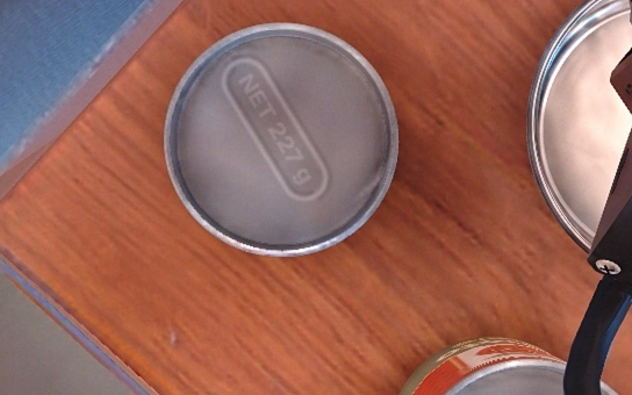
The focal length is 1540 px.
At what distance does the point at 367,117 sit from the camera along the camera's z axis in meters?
0.44

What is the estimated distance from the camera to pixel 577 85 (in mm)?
486

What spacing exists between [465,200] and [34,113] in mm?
584

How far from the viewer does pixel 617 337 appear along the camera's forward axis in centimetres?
48.6

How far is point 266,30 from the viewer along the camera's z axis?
43.0cm

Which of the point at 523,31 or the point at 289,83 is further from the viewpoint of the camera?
the point at 523,31

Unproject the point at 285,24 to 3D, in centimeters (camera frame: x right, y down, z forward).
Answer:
(-0.9, -4.8, 42.8)

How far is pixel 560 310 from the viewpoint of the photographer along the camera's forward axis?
486 millimetres

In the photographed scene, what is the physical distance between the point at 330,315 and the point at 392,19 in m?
0.10

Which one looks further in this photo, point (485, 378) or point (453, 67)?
point (453, 67)

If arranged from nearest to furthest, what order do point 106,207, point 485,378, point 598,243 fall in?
1. point 598,243
2. point 485,378
3. point 106,207

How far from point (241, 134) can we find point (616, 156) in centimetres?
12.7

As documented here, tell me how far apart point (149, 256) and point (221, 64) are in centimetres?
7.9

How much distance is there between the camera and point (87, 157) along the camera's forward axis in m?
0.48

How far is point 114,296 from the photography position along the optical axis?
1.587 ft

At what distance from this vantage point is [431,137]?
0.49 m

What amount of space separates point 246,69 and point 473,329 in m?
0.12

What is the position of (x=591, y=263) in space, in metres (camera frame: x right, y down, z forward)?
(0.041, 0.010, 0.227)

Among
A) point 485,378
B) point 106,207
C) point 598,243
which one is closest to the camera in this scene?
point 598,243

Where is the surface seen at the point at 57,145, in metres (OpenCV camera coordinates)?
(-0.082, -0.016, 0.484)

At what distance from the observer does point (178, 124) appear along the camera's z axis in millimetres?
435

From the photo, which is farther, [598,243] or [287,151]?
[287,151]

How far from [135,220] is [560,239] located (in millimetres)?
135
